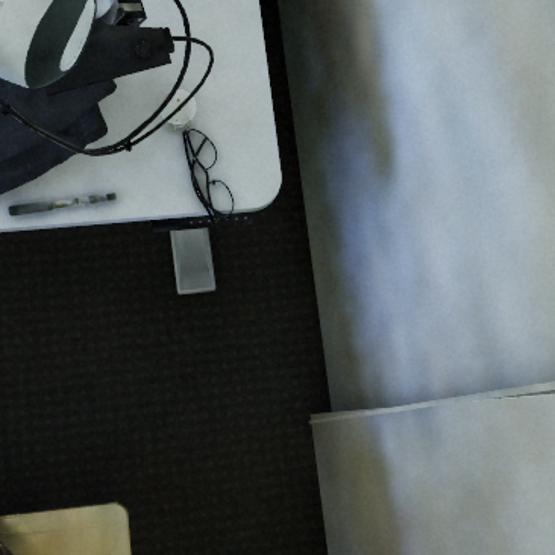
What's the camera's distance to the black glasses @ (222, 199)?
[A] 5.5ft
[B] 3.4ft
B
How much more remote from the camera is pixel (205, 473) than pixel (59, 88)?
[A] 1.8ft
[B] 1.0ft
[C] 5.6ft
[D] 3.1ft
D
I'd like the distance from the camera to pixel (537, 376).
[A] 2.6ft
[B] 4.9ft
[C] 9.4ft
A
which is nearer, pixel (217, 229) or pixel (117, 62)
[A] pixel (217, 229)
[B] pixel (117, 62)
B
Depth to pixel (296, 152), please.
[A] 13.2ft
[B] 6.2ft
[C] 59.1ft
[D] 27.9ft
B
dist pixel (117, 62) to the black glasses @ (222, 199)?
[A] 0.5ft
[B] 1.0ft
B
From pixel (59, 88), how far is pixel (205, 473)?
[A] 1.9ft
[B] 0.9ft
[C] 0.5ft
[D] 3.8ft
D
